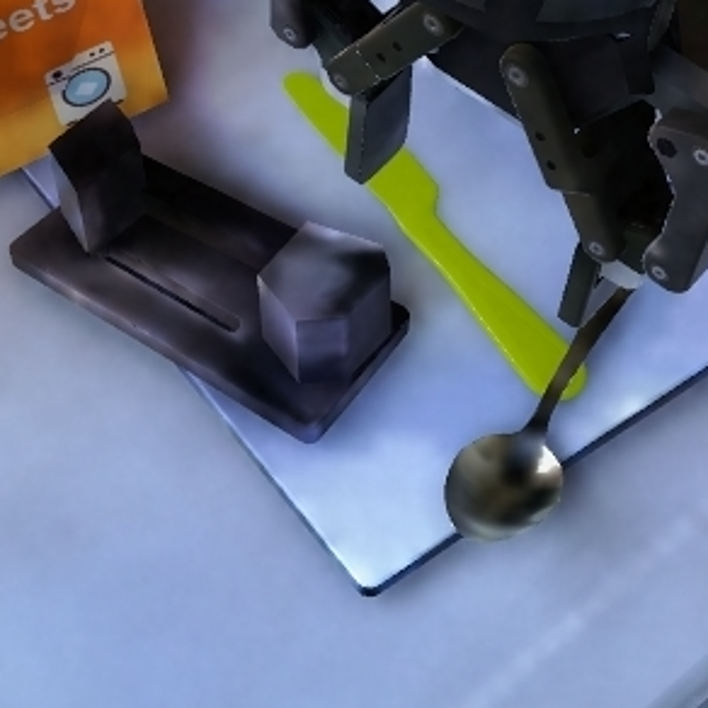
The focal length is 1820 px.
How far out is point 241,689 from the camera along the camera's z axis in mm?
568

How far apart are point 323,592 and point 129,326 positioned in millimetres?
117

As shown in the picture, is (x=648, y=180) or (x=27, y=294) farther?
(x=27, y=294)

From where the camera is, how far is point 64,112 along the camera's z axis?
66.8 centimetres

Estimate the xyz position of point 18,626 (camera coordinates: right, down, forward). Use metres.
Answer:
(-0.107, 0.087, 0.580)

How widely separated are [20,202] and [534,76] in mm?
296

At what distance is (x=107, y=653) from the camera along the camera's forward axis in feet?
1.887

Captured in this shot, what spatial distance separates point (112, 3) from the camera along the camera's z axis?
2.096ft

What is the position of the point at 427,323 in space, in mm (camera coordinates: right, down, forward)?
(26, -11, 637)

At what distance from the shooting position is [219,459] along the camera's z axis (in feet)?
2.018

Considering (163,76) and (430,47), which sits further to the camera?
(163,76)

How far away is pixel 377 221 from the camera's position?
663 millimetres

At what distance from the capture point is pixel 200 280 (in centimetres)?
63.8

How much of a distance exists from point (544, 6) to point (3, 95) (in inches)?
11.73

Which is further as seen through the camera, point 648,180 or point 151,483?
point 151,483

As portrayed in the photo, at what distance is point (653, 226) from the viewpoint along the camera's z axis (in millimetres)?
463

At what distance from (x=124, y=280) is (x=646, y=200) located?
22.9cm
